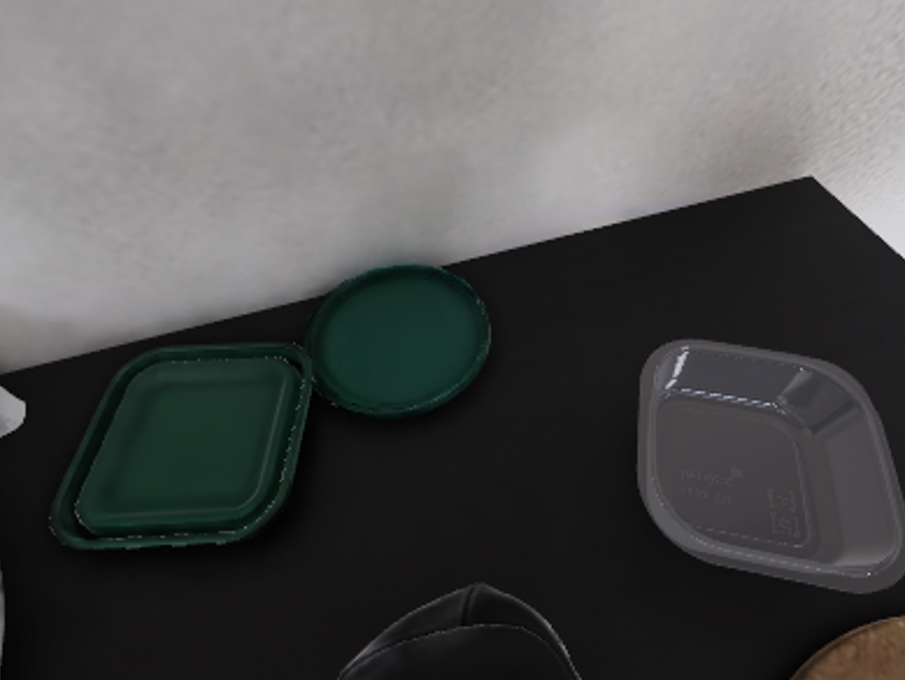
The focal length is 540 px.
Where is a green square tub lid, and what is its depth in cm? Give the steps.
Pixel: (229, 445)
Edge pixels: (79, 445), (299, 445)
Size in the image = 299 - 79 = 220 px
True size ≈ 9.2 cm
Distance = focal length * true size / size in the image = 540 * 9.2 / 220 = 22.6 cm
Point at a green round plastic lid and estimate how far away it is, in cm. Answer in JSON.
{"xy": [380, 322], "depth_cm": 27.1}
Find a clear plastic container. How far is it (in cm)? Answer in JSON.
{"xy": [815, 443], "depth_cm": 22.9}
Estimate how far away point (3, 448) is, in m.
0.23
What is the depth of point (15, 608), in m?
0.20
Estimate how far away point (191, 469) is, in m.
0.22
